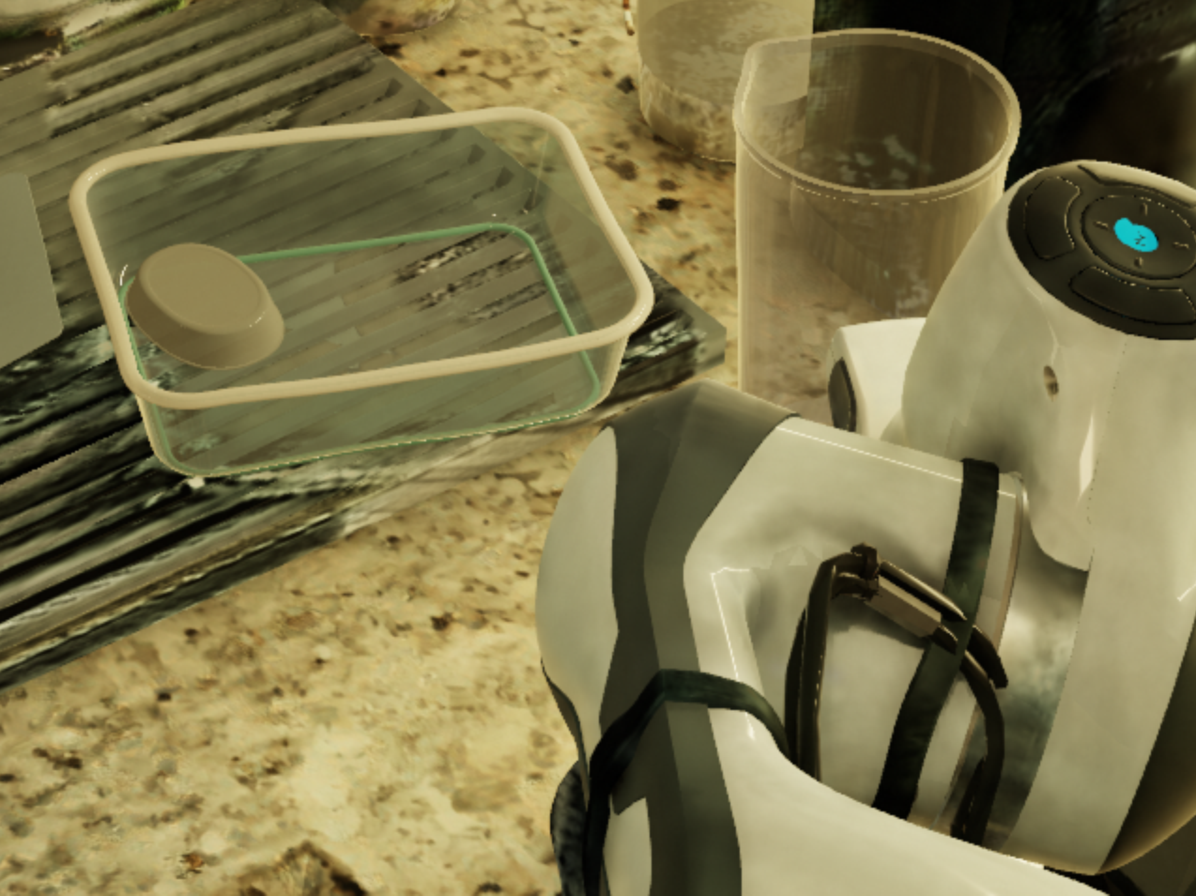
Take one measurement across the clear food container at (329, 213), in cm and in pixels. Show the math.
Real size ≈ 20.4 cm
Edges: (107, 325), (627, 240)
Apparent size = √((627 - 107)² + (325 - 240)²) = 527 px
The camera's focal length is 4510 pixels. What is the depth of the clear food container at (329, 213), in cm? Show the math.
Depth = focal length × real size / apparent size = 4510 × 20.4 / 527 = 174.6 cm
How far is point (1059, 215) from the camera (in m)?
1.182
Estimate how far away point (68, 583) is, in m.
1.651
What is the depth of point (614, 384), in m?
1.747
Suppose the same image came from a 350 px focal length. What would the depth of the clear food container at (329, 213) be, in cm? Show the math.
Depth = focal length × real size / apparent size = 350 × 20.4 / 527 = 13.5 cm
